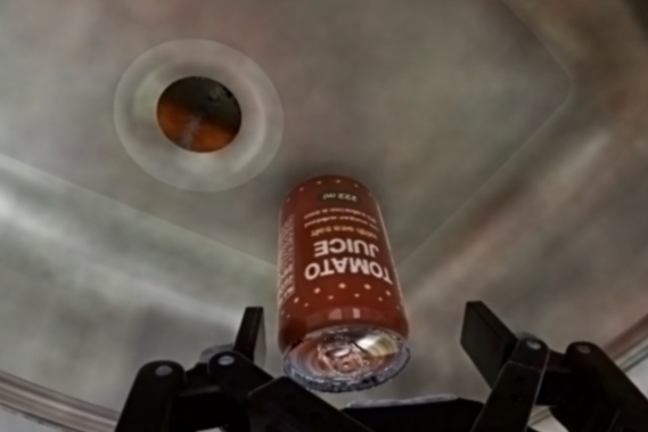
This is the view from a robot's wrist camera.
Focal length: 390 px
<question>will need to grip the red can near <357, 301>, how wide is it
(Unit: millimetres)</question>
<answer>53 millimetres</answer>
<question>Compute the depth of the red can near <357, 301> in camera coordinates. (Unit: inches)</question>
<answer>5.8 inches</answer>
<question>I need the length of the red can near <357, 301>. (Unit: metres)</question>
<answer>0.109 metres</answer>
